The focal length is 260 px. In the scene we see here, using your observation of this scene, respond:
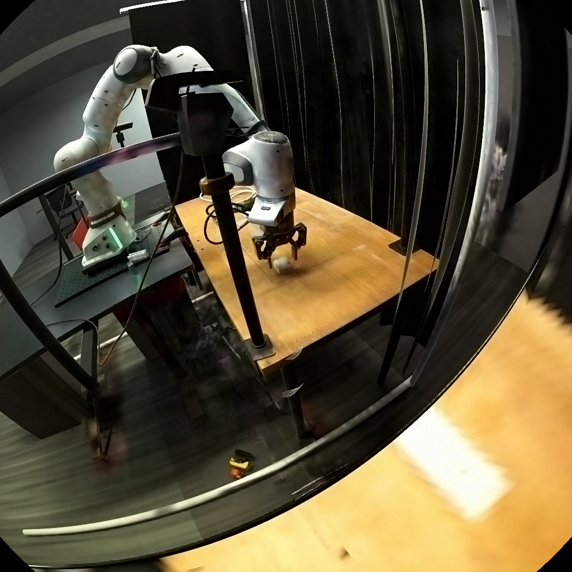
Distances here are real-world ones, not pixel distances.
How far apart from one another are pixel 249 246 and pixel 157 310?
0.785 m

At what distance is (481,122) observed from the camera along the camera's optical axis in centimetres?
44.2

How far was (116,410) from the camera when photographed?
3.853ft

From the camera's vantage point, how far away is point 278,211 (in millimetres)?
530

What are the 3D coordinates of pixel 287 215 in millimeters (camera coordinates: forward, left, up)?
(582, -4, 161)

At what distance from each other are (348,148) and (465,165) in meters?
0.550

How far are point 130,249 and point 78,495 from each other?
134.0 cm

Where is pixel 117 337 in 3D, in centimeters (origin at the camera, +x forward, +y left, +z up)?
(159.1, 121.5, -37.2)

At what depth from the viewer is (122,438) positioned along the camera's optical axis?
1039mm

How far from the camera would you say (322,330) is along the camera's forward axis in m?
0.554

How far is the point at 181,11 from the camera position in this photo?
74.3 cm

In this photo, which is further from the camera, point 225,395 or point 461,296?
point 461,296

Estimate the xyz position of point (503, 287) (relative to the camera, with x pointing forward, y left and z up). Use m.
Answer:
(1.553, -1.698, -0.011)

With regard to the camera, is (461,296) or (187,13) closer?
(187,13)

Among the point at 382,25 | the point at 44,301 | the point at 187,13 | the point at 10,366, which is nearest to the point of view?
the point at 10,366

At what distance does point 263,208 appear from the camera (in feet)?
1.767

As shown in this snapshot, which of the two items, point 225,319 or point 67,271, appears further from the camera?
point 225,319

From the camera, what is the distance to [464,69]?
1.274ft

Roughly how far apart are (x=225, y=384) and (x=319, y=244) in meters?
0.912

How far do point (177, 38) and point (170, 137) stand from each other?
1.255 m

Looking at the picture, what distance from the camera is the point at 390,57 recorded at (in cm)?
52.6

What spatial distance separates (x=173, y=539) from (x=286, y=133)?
2.005 m

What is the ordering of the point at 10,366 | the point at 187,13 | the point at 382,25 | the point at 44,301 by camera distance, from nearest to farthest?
the point at 10,366
the point at 382,25
the point at 44,301
the point at 187,13
